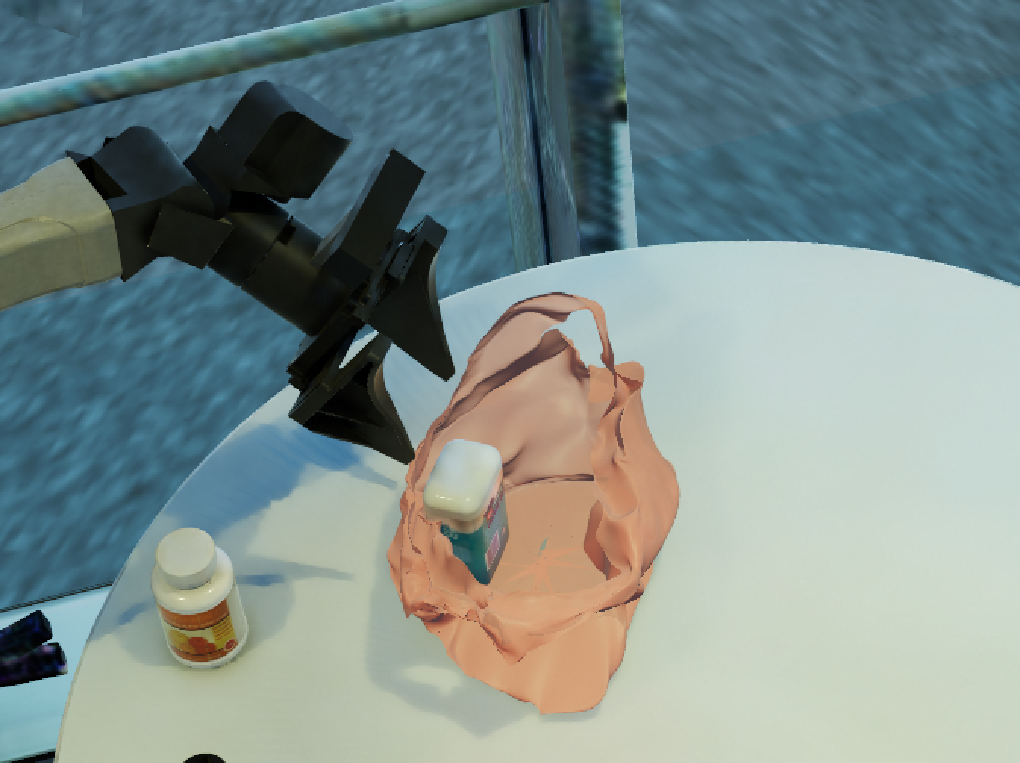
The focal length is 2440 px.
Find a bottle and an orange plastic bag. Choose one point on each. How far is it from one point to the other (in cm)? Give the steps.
Bottle: at (197, 618), depth ≈ 161.3 cm
Orange plastic bag: at (556, 609), depth ≈ 154.0 cm
Gap in the image plane ≈ 23.5 cm
Depth gap = 161.3 - 154.0 = 7.3 cm
Total distance = √(gap in the image plane² + depth gap²) = √(23.5² + 7.3²) = 24.6 cm
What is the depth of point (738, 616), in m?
1.646
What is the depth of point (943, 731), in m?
1.570
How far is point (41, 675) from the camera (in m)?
1.798
